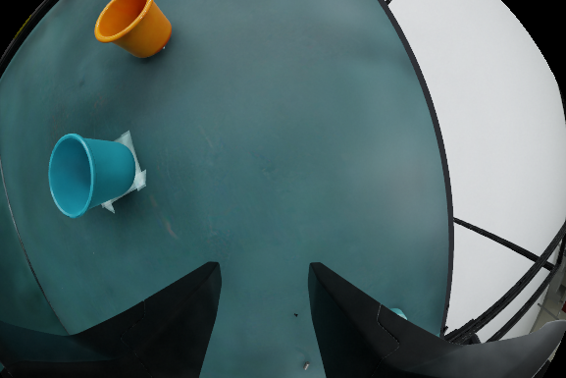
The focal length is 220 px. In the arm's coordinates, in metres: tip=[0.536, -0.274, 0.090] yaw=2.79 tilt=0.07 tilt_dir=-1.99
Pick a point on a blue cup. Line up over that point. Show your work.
Blue cup: at (92, 165)
Going straight down, the gripper lands at: (268, 207)
Error right in the image ≈ -0.125 m
Error up in the image ≈ 0.048 m
Image right, in the arm's axes = (cos(yaw), sin(yaw)) = (cos(2.79), sin(2.79)) = (-0.939, 0.344)
Image up, in the arm's axes = (-sin(yaw), cos(yaw)) = (-0.344, -0.939)
Move = error right × image right + error up × image up = -0.125 × (-0.939, 0.344) + 0.048 × (-0.344, -0.939) = (0.101, -0.088) m
Target = tip + move = (0.536, -0.274) + (0.101, -0.088) = (0.637, -0.362) m
Length of the move = √(0.101² + (-0.088)²) = 0.134 m
Lined up already (within 0.02 m)? 0.134 ≥ 0.02, so no
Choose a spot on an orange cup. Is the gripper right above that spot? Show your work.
Orange cup: at (133, 13)
Going straight down, the gripper lands at: (268, 207)
Error right in the image ≈ -0.129 m
Error up in the image ≈ 0.200 m
Image right, in the arm's axes = (cos(yaw), sin(yaw)) = (cos(2.79), sin(2.79)) = (-0.939, 0.344)
Image up, in the arm's axes = (-sin(yaw), cos(yaw)) = (-0.344, -0.939)
Move = error right × image right + error up × image up = -0.129 × (-0.939, 0.344) + 0.200 × (-0.344, -0.939) = (0.052, -0.232) m
Target = tip + move = (0.536, -0.274) + (0.052, -0.232) = (0.588, -0.506) m
Length of the move = √(0.052² + (-0.232)²) = 0.238 m
Lined up (within 0.02 m)? 0.238 ≥ 0.02, so no
